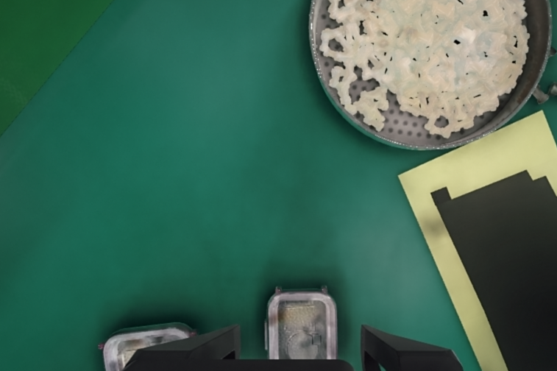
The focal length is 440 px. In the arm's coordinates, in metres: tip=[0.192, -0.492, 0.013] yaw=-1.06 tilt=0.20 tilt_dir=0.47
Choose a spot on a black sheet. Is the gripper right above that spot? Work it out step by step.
Black sheet: at (541, 322)
Where the gripper would land: (300, 329)
Error right in the picture ≈ 0.125 m
Error up in the picture ≈ 0.002 m
Picture right, in the arm's axes = (cos(yaw), sin(yaw)) = (cos(-1.06), sin(-1.06)) = (0.489, -0.872)
Picture up, in the arm's axes = (-sin(yaw), cos(yaw)) = (0.872, 0.489)
Move = error right × picture right + error up × picture up = 0.125 × (0.489, -0.872) + 0.002 × (0.872, 0.489) = (0.063, -0.108) m
New position = tip + move = (0.192, -0.492) + (0.063, -0.108) = (0.255, -0.600) m
Length of the move = √(0.063² + (-0.108)²) = 0.125 m
Lined up (within 0.02 m)? 0.125 ≥ 0.02, so no
